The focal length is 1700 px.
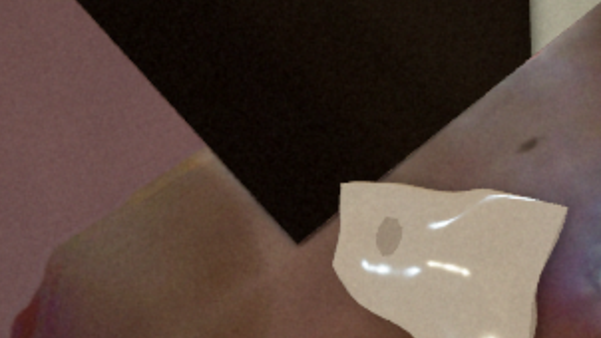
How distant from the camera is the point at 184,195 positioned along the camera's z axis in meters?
1.252

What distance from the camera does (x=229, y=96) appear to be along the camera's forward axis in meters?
2.201

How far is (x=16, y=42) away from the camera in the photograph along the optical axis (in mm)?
1344

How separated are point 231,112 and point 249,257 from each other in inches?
38.69

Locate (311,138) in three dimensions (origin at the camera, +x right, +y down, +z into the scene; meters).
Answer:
(0.014, -0.039, 2.147)

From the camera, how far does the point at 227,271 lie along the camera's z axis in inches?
47.91

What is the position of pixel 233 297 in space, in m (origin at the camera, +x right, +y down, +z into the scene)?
(-0.047, 0.091, 1.207)

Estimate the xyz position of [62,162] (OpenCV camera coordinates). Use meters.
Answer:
(-0.178, -0.005, 1.288)

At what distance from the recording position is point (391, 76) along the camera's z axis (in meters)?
2.160

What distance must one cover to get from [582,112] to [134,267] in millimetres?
341

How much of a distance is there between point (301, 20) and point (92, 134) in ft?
3.155

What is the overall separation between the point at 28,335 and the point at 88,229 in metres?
0.089

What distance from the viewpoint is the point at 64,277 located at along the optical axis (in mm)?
1245

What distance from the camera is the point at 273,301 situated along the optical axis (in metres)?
1.199

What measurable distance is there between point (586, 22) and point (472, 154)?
0.132 meters

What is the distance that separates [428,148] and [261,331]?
17.9 cm

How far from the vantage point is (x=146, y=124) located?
1.286m

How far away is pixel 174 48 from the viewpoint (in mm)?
2252
